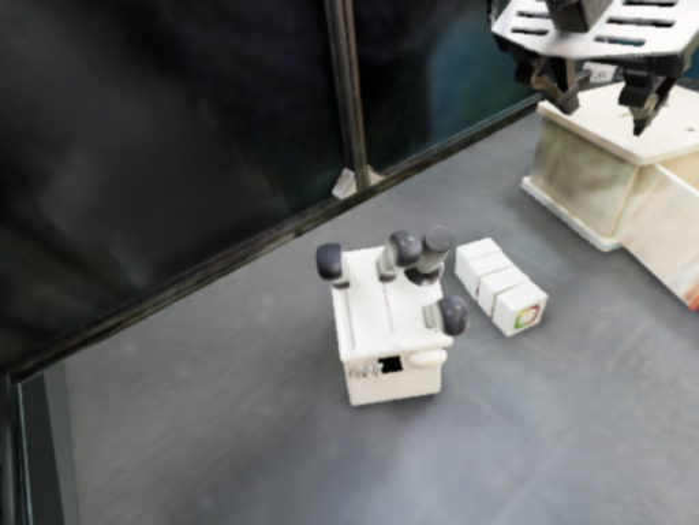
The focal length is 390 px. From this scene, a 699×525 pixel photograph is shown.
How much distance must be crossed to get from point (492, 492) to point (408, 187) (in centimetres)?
38.8

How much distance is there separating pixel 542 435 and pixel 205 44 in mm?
426

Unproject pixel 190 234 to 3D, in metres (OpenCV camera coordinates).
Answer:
(-0.176, -0.031, 0.430)

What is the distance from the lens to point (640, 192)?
366mm

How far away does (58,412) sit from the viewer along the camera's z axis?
34.6 cm

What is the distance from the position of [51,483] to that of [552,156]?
1.880 feet

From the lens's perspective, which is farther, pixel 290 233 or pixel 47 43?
pixel 290 233

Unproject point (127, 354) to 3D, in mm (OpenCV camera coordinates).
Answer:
(-219, 91, 384)

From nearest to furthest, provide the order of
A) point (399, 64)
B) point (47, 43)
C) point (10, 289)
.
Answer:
point (47, 43), point (10, 289), point (399, 64)

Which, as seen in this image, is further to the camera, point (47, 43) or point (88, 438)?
point (88, 438)

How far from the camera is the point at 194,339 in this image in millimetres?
388

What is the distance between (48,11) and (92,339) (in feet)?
0.949

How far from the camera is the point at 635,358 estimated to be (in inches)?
12.56

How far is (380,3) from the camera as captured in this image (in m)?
0.432

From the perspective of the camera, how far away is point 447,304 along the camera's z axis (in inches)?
7.25

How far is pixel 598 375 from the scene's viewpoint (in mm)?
312

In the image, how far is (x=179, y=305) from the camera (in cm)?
42.6
